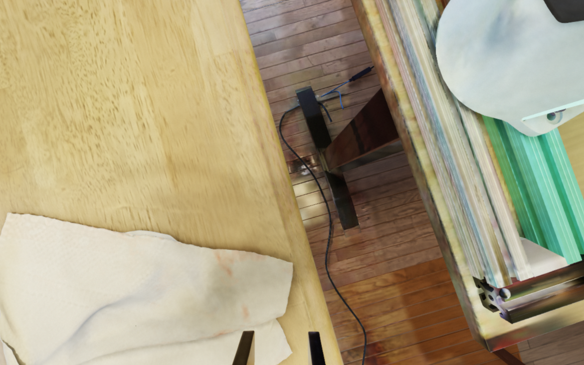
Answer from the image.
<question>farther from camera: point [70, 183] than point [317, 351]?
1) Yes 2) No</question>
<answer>1)</answer>
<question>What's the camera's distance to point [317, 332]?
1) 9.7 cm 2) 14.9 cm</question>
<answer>2)</answer>
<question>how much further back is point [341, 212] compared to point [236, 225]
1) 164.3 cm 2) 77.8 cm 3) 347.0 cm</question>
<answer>2)</answer>
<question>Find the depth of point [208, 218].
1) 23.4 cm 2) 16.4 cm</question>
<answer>1)</answer>
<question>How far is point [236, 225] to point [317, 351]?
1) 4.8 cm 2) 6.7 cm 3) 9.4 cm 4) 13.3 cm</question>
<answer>4)</answer>
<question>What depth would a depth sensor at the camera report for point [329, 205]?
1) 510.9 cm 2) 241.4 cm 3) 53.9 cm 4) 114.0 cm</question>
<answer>4)</answer>
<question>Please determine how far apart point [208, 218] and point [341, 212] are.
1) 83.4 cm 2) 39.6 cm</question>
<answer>1)</answer>
